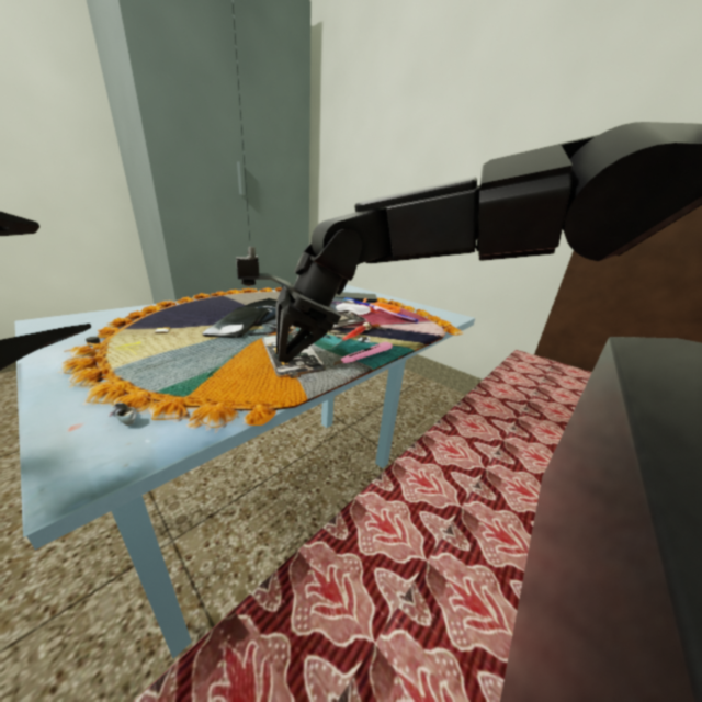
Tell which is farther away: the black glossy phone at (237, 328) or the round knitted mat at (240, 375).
the black glossy phone
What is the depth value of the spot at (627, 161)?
9.1 in
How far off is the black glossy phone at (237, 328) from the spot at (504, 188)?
17.2 in
